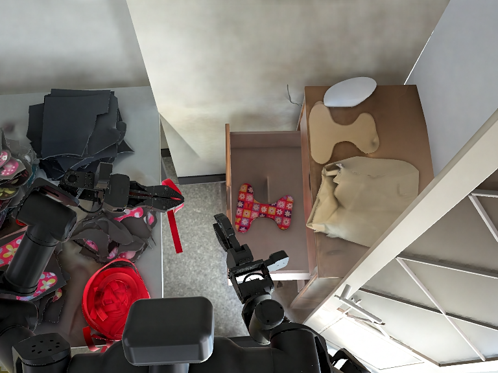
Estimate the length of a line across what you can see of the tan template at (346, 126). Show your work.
Physical span ≈ 20.3 cm
Opposite edges: (309, 135), (374, 120)
Span in pixels = √((374 - 309)² + (135 - 120)²) = 67 px
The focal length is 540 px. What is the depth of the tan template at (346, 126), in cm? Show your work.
Depth = focal length · physical span / span in pixels = 540 · 20.3 / 67 = 163.6 cm
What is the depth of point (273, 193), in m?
1.87
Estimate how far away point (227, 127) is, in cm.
182.4
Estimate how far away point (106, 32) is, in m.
1.62
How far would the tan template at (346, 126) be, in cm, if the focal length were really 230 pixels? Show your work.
Depth = focal length · physical span / span in pixels = 230 · 20.3 / 67 = 69.7 cm
